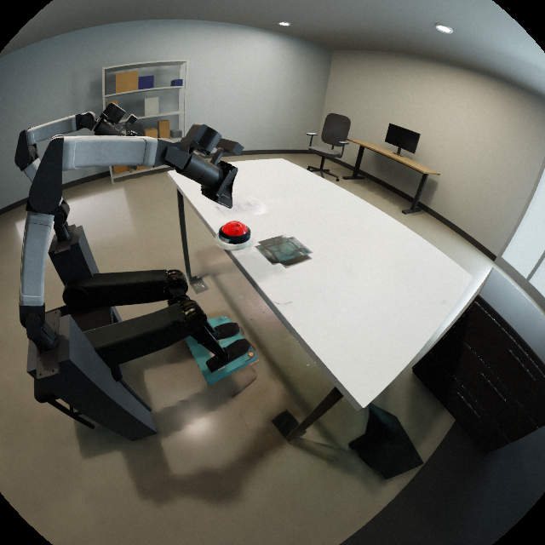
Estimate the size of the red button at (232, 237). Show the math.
Physical span ≈ 9.2 cm
Endpoints: (232, 220), (232, 250)
Apparent span = 250 − 220 = 30 px
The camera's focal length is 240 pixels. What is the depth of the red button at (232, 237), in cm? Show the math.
Distance = focal length × physical span ÷ apparent span = 240 × 9.2 ÷ 30 = 73.6 cm
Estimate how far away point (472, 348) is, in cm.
84.7
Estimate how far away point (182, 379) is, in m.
1.097
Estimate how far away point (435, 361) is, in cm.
105.2
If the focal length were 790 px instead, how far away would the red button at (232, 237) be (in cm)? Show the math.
Distance = focal length × physical span ÷ apparent span = 790 × 9.2 ÷ 30 = 242.3 cm
